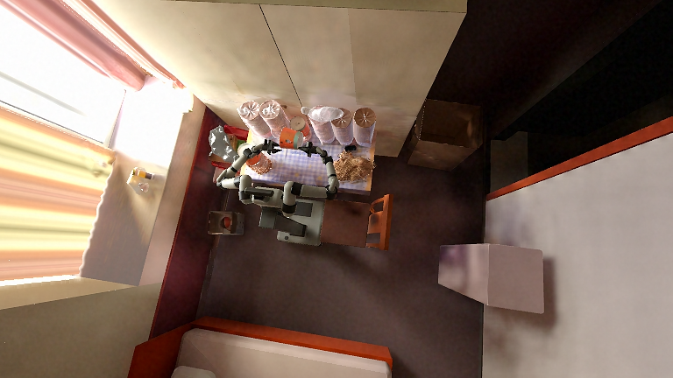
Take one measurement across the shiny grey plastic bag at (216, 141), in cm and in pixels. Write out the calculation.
Actual span ≈ 35.4 cm
Endpoints: (210, 131), (227, 161)
Span in the image = √((227 − 210)² + (161 − 131)²) = 34 px
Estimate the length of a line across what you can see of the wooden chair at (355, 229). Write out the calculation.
Actual span ≈ 42.8 cm
Endpoints: (354, 246), (358, 202)
Span in the image = √((358 − 354)² + (246 − 202)²) = 44 px
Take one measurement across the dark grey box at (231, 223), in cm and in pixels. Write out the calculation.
Actual span ≈ 36.8 cm
Endpoints: (209, 223), (244, 223)
Span in the image = 244 − 209 = 35 px
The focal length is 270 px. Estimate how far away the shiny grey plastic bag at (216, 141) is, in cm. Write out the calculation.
Distance from the camera = focal length × actual span ÷ span in the image = 270 × 35.4 ÷ 34 = 281.1 cm
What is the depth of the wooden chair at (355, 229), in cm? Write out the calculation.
Distance from the camera = focal length × actual span ÷ span in the image = 270 × 42.8 ÷ 44 = 262.6 cm
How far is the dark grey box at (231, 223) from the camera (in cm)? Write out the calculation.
Distance from the camera = focal length × actual span ÷ span in the image = 270 × 36.8 ÷ 35 = 283.9 cm
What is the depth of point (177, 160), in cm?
236.3
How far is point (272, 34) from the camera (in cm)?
149.0
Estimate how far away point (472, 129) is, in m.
2.601
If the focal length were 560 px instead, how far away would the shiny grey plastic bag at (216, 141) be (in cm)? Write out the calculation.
Distance from the camera = focal length × actual span ÷ span in the image = 560 × 35.4 ÷ 34 = 583.1 cm
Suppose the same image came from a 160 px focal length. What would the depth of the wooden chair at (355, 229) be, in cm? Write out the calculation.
Distance from the camera = focal length × actual span ÷ span in the image = 160 × 42.8 ÷ 44 = 155.6 cm
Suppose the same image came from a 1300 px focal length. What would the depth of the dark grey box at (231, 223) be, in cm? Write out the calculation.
Distance from the camera = focal length × actual span ÷ span in the image = 1300 × 36.8 ÷ 35 = 1366.9 cm
